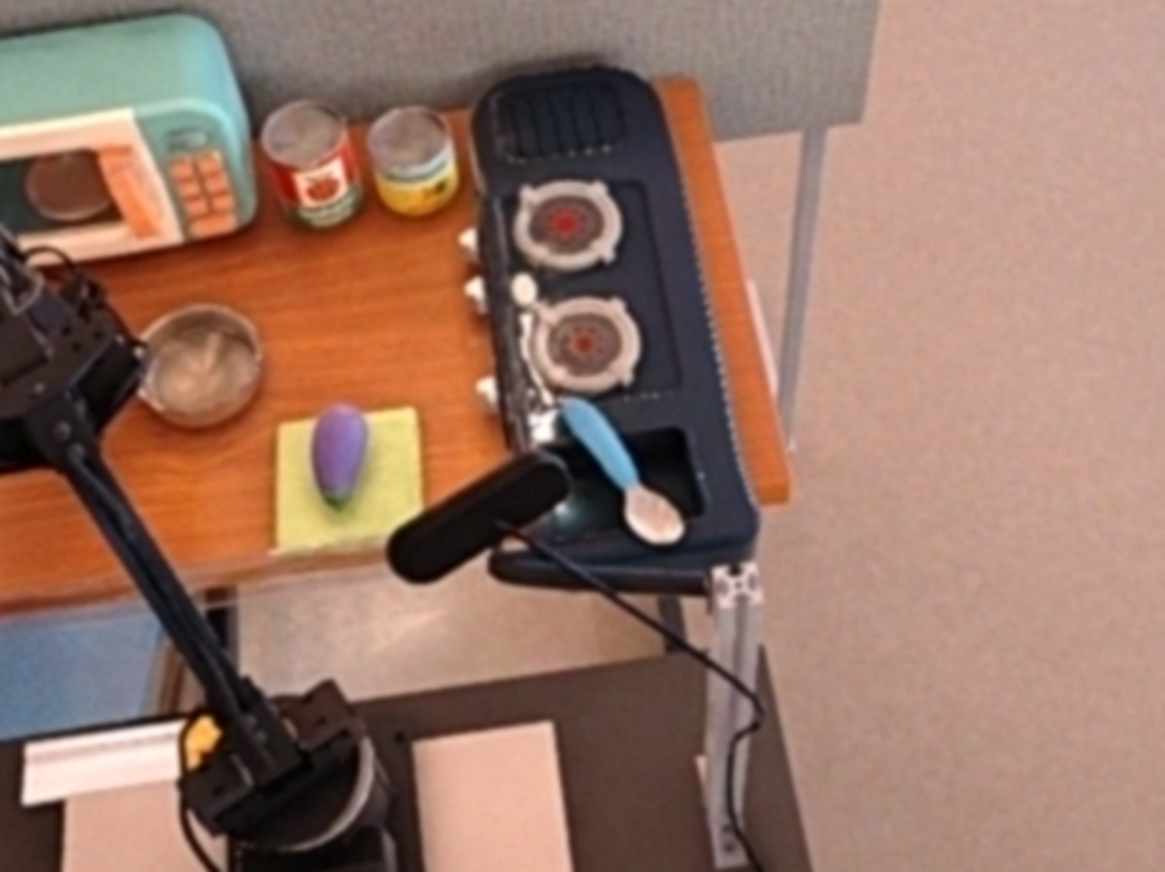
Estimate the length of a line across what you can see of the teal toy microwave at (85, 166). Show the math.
True size ≈ 18.0 cm
Opposite edges: (65, 29), (99, 256)
Size in pixels = √((99 - 65)² + (256 - 29)²) = 230 px
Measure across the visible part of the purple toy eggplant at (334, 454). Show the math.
True size ≈ 6.8 cm
Opposite edges: (322, 499), (348, 407)
Size in pixels = √((348 - 322)² + (499 - 407)²) = 96 px
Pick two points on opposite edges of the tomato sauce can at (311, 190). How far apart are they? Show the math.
True size ≈ 6.5 cm
Opposite edges: (280, 198), (359, 179)
Size in pixels = √((359 - 280)² + (198 - 179)²) = 81 px
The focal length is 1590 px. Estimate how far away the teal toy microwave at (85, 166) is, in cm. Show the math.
Distance from the camera = focal length · true size / size in pixels = 1590 · 18.0 / 230 = 124.4 cm
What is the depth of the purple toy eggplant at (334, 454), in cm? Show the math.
Distance from the camera = focal length · true size / size in pixels = 1590 · 6.8 / 96 = 112.6 cm
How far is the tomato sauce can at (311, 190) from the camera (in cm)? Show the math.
Distance from the camera = focal length · true size / size in pixels = 1590 · 6.5 / 81 = 127.6 cm
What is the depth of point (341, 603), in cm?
188.9
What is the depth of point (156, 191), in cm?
122.5
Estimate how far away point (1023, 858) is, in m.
1.687
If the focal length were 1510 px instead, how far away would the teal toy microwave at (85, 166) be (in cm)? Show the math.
Distance from the camera = focal length · true size / size in pixels = 1510 · 18.0 / 230 = 118.2 cm
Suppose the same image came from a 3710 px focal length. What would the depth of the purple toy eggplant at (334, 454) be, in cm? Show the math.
Distance from the camera = focal length · true size / size in pixels = 3710 · 6.8 / 96 = 262.8 cm
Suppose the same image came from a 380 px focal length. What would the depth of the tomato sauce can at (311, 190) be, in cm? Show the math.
Distance from the camera = focal length · true size / size in pixels = 380 · 6.5 / 81 = 30.5 cm
